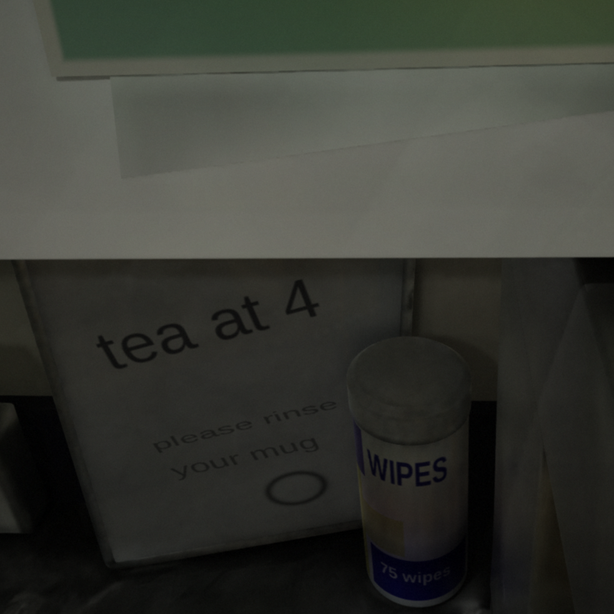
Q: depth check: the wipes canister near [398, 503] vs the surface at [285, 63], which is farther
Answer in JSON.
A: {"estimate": "wipes canister near [398, 503]"}
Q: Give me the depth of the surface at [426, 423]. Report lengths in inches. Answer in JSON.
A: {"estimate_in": 22.2}
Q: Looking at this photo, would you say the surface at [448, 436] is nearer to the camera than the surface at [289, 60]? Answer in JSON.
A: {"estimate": false}
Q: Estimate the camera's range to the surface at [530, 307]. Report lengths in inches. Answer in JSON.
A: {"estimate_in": 14.5}
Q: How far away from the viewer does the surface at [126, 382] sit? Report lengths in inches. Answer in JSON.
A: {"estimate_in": 25.0}
